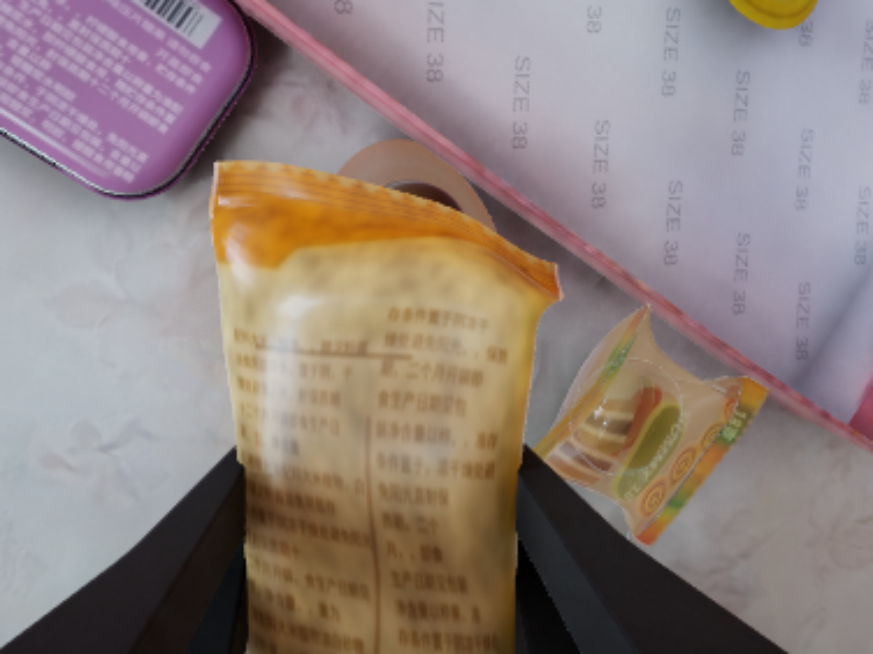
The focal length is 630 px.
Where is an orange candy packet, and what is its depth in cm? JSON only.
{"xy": [618, 437], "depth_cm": 14.8}
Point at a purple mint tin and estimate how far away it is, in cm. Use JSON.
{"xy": [147, 66], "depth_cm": 12.4}
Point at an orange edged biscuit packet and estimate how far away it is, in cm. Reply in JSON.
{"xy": [393, 286], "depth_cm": 8.8}
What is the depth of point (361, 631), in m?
0.09
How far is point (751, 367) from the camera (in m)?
0.14
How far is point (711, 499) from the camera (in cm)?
18.5
